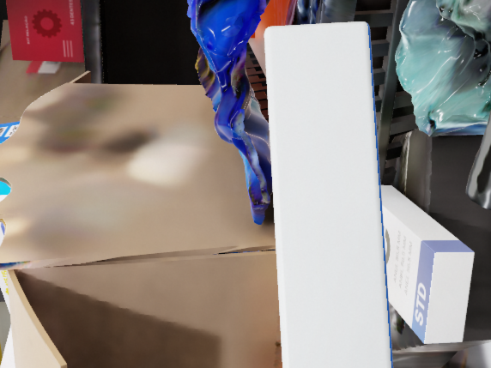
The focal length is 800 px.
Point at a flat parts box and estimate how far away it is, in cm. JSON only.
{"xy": [338, 113], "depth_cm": 9.4}
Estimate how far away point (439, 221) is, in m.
0.462
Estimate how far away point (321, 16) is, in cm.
43.4
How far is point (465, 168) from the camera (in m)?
0.467
